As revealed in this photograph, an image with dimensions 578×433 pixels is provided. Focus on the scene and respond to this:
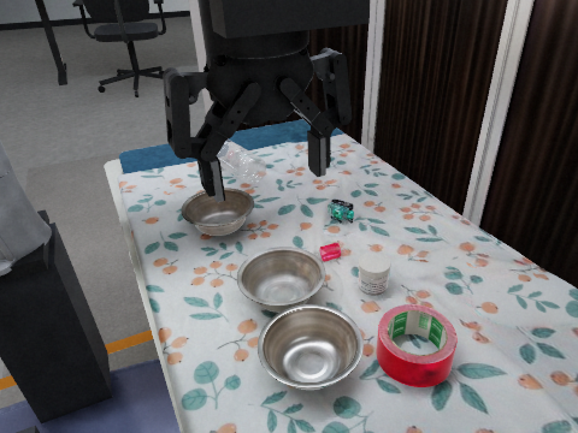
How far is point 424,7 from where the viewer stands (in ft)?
3.255

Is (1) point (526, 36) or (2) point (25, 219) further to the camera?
(2) point (25, 219)

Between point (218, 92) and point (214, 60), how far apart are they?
21mm

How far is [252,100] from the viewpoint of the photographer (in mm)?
325

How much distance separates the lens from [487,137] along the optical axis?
2.802 feet

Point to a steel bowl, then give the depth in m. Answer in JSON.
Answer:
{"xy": [299, 277], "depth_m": 0.736}

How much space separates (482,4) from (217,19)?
746 mm

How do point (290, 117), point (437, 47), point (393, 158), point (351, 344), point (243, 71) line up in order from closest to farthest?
point (243, 71) → point (351, 344) → point (437, 47) → point (393, 158) → point (290, 117)

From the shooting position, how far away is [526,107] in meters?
0.776

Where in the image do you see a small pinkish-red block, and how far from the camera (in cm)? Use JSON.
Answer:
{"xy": [329, 253], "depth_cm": 77.8}

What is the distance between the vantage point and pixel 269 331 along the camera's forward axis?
0.595m

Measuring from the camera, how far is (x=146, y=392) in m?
1.031

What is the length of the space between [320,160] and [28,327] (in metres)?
0.733

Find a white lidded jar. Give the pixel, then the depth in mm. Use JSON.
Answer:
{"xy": [371, 283], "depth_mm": 685}

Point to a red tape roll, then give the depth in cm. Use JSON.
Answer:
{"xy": [419, 321], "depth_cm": 61.3}

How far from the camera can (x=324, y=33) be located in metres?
1.338

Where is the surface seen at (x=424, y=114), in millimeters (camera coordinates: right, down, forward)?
(334, -250, 1072)

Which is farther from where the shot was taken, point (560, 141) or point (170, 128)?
point (560, 141)

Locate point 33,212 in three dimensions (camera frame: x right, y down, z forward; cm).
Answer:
(-44.3, -0.7, 81.8)

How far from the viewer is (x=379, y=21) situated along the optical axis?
1.188 metres

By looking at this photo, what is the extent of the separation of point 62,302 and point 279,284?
1.386 feet
